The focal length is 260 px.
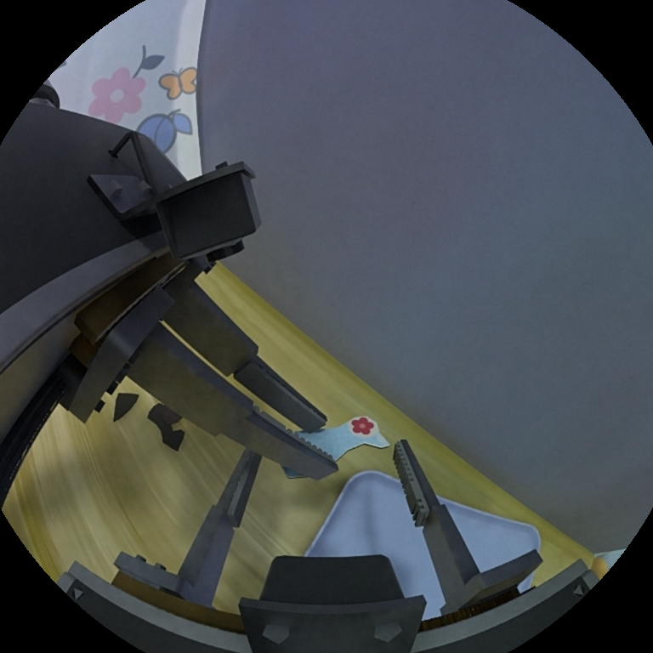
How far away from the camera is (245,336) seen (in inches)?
4.06

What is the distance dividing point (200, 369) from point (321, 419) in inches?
3.07

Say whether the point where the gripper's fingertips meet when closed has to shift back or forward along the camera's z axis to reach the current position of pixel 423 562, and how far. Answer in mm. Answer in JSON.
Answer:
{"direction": "forward", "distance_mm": 38}

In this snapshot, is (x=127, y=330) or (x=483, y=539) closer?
(x=127, y=330)

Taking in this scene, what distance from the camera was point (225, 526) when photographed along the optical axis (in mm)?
77

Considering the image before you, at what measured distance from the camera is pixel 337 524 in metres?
0.203

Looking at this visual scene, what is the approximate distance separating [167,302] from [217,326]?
1.56 inches

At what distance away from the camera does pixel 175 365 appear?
0.061 metres

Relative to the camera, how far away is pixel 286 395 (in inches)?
4.46

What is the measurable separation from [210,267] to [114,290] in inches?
2.09

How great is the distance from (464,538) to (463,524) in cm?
1.9

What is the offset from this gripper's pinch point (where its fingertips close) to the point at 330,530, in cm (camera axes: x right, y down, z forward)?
(0.3, 12.8, 6.1)

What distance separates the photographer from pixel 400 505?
0.222 m

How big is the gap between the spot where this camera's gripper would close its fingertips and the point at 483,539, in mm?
261

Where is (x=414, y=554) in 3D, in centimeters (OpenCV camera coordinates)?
(9.1, 23.6, 18.1)

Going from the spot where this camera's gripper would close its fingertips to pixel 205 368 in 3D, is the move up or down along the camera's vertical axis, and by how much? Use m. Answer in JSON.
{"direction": "up", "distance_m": 0.060}

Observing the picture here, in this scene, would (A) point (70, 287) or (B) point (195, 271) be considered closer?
(A) point (70, 287)

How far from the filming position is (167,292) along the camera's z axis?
84 millimetres

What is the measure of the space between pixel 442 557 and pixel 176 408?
0.108m

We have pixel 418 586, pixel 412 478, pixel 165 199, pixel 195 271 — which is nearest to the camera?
pixel 165 199

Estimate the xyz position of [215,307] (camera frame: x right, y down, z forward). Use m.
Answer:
(-0.044, -0.008, 0.095)

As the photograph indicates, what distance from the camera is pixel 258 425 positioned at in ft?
0.260

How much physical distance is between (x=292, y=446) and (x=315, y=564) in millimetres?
55

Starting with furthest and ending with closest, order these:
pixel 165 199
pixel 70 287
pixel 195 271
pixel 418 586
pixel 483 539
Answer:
1. pixel 483 539
2. pixel 418 586
3. pixel 195 271
4. pixel 165 199
5. pixel 70 287

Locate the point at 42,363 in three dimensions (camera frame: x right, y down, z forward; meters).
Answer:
(-0.052, 0.007, 0.026)

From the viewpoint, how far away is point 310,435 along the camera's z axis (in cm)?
12.8

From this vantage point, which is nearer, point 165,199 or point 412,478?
point 165,199
